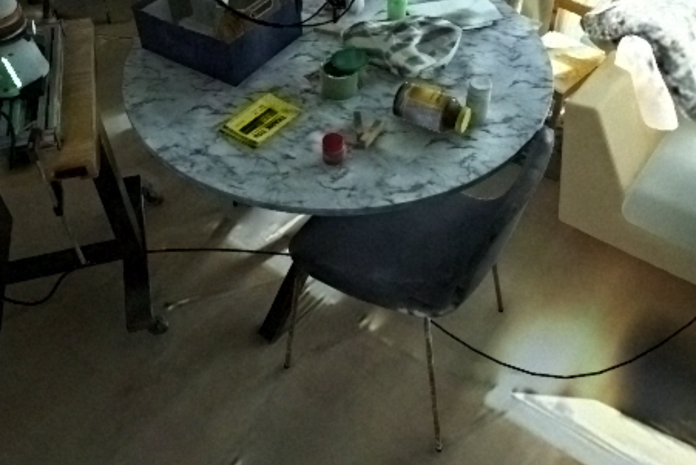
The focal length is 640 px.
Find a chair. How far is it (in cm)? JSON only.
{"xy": [383, 261], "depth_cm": 151.7}
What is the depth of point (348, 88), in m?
1.454
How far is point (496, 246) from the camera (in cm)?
121.7
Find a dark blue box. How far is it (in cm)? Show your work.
Position in the image: (156, 20)
Edge pixels: (134, 17), (271, 58)
Size in the image = sqrt((271 - 134)**2 + (58 - 17)**2) = 143 px
Real size ~ 34.0 cm
Distance = focal length * real size / size in the image = 640 * 34.0 / 143 = 152.2 cm
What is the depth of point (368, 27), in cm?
154.4
